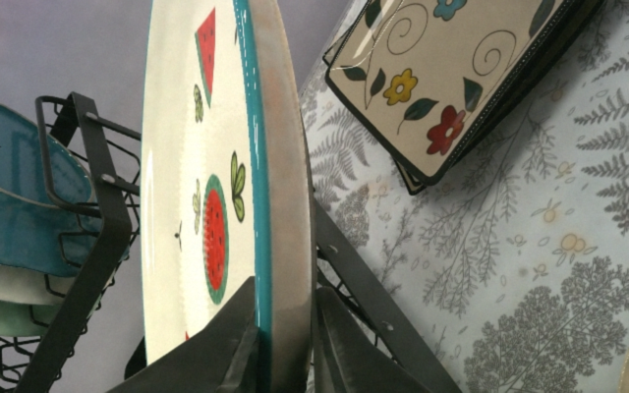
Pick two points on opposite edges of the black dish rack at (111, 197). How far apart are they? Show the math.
Real span: about 20.8 cm
Opposite edges: (56, 381), (96, 106)
Apparent span = sqrt((96 - 56)^2 + (381 - 106)^2) = 278 px
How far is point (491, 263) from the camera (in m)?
0.46
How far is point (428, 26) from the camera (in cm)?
53.6
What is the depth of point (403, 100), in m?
0.53
